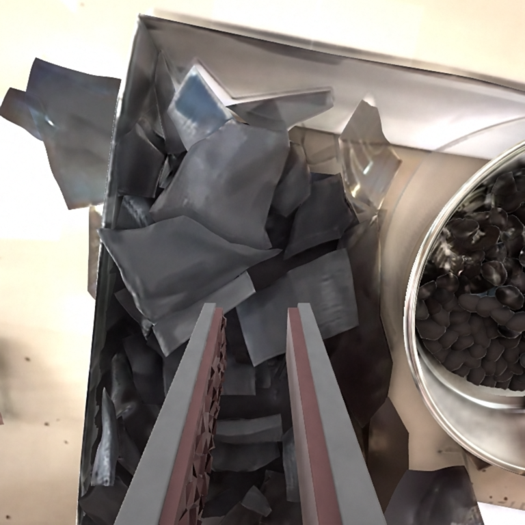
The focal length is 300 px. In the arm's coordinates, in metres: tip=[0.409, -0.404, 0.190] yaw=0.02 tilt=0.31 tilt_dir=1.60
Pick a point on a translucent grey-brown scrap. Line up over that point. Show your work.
Translucent grey-brown scrap: at (371, 171)
Spot straight below the gripper: (260, 276)
Error right in the picture: about 0.075 m
Error up in the picture: about 0.071 m
Picture right, in the arm's axes = (cos(yaw), sin(yaw)) = (cos(0.02), sin(0.02)) = (1.000, 0.020)
Picture up, in the arm's axes = (-sin(yaw), cos(yaw)) = (-0.020, 1.000)
Move = error right * picture right + error up * picture up = 0.075 * (1.000, 0.020) + 0.071 * (-0.020, 1.000) = (0.074, 0.072) m
New position = tip + move = (0.409, -0.404) + (0.074, 0.072) = (0.483, -0.332) m
Length of the move = sqrt(0.074^2 + 0.072^2) = 0.103 m
Lined up before moving (within 0.02 m)? 0.103 >= 0.02, so no
